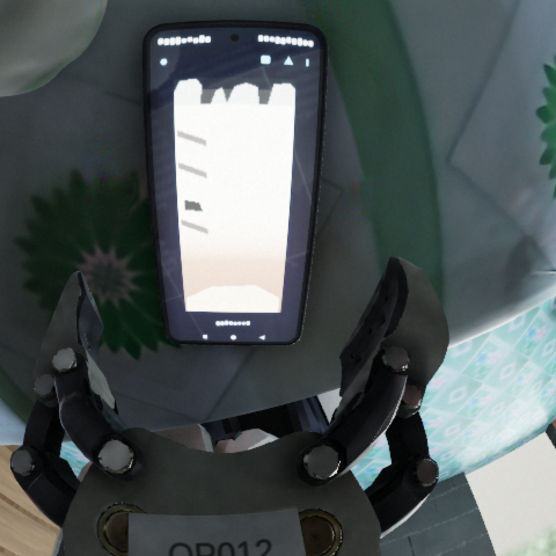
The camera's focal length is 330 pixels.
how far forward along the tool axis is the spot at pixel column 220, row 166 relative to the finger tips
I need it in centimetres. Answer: About 3.0 centimetres, forward only.
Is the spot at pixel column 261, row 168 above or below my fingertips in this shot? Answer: The spot at pixel column 261, row 168 appears above the fingertips in the shot.
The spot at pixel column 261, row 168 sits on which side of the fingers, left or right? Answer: Should be right.
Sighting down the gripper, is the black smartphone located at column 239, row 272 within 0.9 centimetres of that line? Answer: no
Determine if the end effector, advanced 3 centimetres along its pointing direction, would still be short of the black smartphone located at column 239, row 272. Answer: no
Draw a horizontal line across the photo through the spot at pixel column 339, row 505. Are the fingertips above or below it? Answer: The fingertips appear above the spot at pixel column 339, row 505 in the photo.
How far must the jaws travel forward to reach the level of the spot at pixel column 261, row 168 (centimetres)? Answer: It's 3.0 centimetres.
